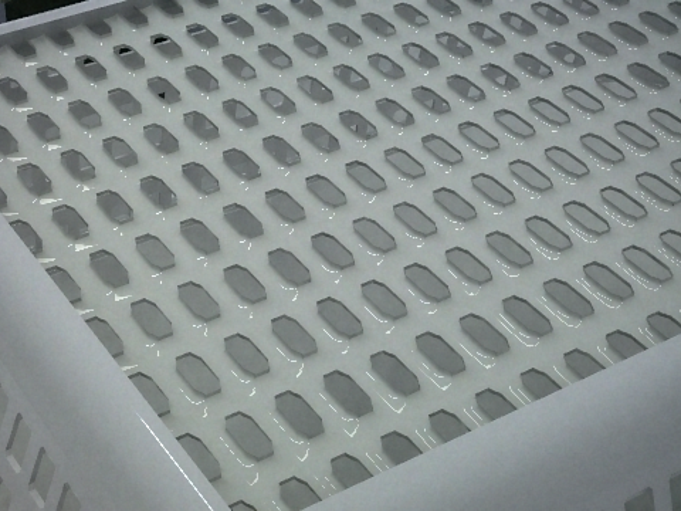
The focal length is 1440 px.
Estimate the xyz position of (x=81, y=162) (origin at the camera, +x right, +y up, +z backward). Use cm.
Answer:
(-13.3, 4.8, -73.7)

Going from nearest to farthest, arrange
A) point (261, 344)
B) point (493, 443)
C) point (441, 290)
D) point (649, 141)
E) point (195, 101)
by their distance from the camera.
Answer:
point (493, 443) → point (261, 344) → point (195, 101) → point (441, 290) → point (649, 141)

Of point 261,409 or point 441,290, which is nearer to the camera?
point 261,409

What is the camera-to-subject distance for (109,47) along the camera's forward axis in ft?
1.152

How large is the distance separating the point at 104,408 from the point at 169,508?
0.026m

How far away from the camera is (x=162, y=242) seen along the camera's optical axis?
0.946 feet

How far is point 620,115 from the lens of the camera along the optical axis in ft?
1.079

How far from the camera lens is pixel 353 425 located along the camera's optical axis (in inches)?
9.74

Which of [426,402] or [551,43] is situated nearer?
[426,402]

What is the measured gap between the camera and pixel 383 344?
265mm

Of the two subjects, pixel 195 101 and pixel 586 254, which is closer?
pixel 586 254

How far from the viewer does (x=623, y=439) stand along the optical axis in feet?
0.815

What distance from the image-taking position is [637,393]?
25.1cm

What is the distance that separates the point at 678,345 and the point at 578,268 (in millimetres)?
31

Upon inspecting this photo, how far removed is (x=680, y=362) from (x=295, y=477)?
0.073 m

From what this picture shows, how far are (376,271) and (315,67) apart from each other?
0.080m

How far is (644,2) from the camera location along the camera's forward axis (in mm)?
373

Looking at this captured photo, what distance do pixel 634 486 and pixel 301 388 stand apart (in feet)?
0.199

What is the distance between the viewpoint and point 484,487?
23.6 cm

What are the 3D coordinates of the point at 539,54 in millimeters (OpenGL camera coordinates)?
(48, 49, -351)

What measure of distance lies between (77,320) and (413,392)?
0.063 m

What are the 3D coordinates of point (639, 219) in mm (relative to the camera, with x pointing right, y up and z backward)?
(61, 7, -295)

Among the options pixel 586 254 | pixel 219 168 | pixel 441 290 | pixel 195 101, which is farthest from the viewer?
pixel 441 290
